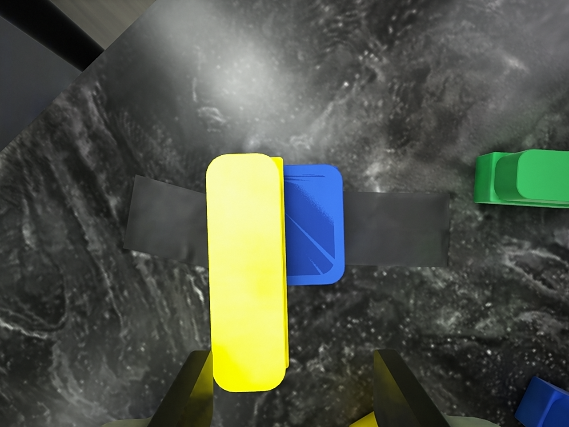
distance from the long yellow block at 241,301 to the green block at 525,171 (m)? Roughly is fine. 0.17 metres.
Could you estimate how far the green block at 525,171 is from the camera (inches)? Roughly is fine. 7 inches.
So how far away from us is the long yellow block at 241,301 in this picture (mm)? 125 millimetres.
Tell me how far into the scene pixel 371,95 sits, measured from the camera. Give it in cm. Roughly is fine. 22 centimetres.
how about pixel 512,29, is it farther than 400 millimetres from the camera No.
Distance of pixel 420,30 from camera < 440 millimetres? Yes.
